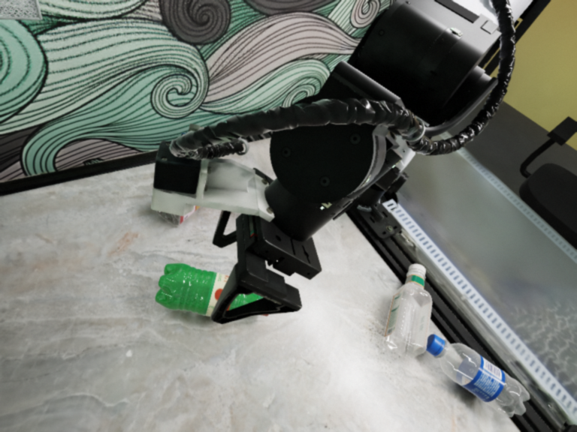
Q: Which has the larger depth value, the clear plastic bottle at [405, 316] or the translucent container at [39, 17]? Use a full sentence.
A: As for the clear plastic bottle at [405, 316] and the translucent container at [39, 17], the farther away is the clear plastic bottle.
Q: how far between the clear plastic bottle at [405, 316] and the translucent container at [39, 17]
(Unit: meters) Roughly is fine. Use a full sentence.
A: Between the clear plastic bottle at [405, 316] and the translucent container at [39, 17], the distance is 0.60 metres.
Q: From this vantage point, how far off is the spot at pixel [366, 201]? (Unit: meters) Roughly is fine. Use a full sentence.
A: The spot at pixel [366, 201] is at a depth of 0.70 metres.
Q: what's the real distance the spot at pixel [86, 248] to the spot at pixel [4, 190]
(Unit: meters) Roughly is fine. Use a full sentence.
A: From the spot at pixel [86, 248] to the spot at pixel [4, 190] it is 0.18 metres.
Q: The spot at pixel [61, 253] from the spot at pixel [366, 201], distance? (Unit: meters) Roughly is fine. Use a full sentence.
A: The Euclidean distance from the spot at pixel [61, 253] to the spot at pixel [366, 201] measures 0.53 metres.
